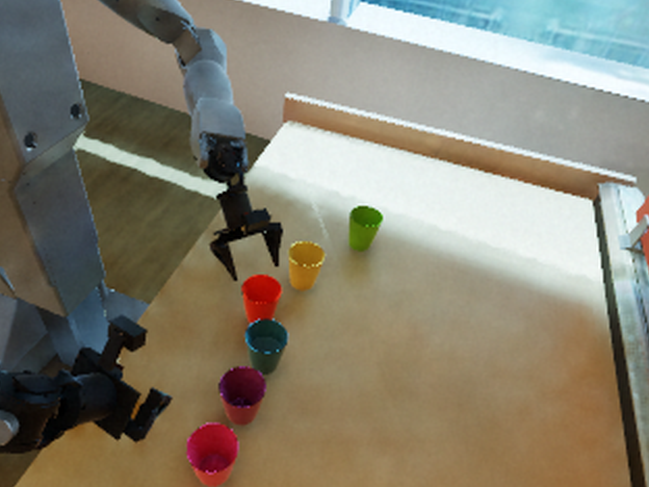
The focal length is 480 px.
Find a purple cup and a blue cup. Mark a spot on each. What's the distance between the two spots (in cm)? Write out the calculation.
Purple cup: pixel (246, 396), depth ≈ 85.8 cm
Blue cup: pixel (258, 336), depth ≈ 90.4 cm
Gap across the image ≈ 10.5 cm
Depth gap = 90.4 - 85.8 = 4.6 cm
Distance = √(gap across the image² + depth gap²) = √(10.5² + 4.6²) = 11.5 cm
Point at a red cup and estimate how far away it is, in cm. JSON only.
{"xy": [265, 288], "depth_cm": 97.6}
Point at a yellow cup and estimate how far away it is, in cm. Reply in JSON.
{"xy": [302, 252], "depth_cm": 104.8}
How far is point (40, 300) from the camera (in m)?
1.19
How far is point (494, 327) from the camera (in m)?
1.02
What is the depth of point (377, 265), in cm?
112.2
